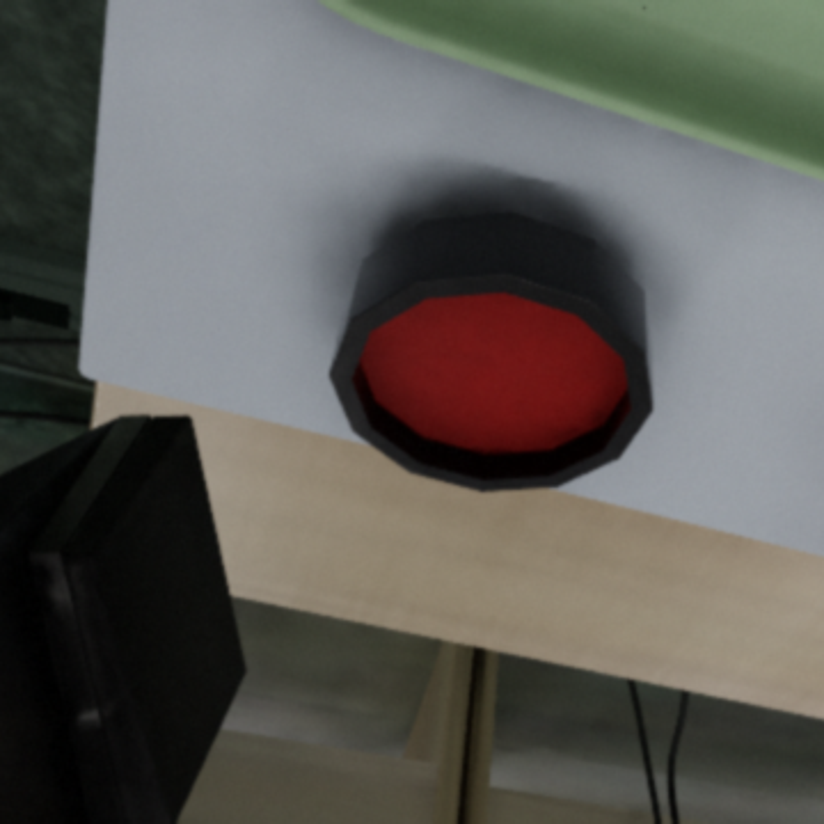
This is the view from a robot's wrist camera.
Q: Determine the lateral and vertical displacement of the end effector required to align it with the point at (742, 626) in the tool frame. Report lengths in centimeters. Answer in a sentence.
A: To line the gripper up with the point at (742, 626), it should move 4.0cm right and 13.7cm down.
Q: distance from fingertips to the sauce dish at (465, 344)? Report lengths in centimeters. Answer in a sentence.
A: The distance separating the sauce dish from the fingertips is 8.7cm.
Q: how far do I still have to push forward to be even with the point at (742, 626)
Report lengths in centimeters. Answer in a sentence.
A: Moving straight along its axis, the tool tip reaches the level of the point at (742, 626) after 17.2cm.
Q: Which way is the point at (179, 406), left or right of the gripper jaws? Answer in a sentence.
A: From the hand's current position, the point at (179, 406) is to the left.
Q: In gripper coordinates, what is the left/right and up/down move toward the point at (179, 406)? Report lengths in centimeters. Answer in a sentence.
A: The in-plane displacement from the gripper axis to the point at (179, 406) amounts to 9.1cm left and 5.6cm down.
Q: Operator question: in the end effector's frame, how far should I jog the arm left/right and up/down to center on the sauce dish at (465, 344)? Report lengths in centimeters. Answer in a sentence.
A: The in-plane displacement from the gripper axis to the sauce dish at (465, 344) amounts to 2.1cm left and 1.7cm down.
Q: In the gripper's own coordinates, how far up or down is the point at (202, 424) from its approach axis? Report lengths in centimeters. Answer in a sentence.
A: For the arm to point straight at the point at (202, 424), its up/down shift in gripper coordinates is 6.1cm down.
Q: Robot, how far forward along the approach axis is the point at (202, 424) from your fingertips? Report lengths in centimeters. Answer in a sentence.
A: Along where the gripper points, the separation between its tips and the point at (202, 424) is 14.4cm.
